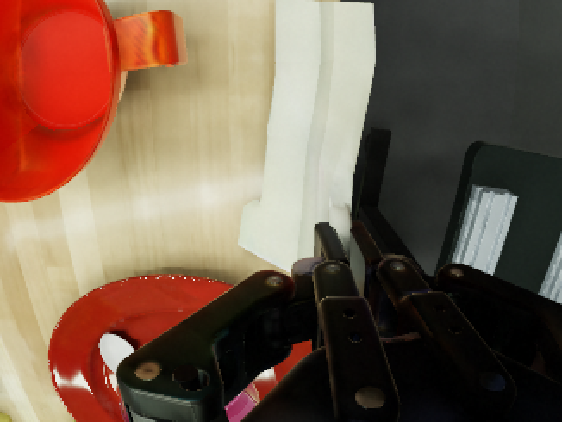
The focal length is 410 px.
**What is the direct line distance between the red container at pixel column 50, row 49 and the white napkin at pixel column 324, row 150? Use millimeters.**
198 mm.

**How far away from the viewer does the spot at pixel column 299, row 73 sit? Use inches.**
9.2 in.

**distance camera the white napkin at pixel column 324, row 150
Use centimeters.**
19.1 cm.

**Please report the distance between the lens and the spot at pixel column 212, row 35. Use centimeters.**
24.2 cm.

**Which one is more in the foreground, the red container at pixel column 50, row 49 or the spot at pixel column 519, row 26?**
The red container at pixel column 50, row 49.

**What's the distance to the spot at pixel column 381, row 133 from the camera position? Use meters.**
1.171 m.

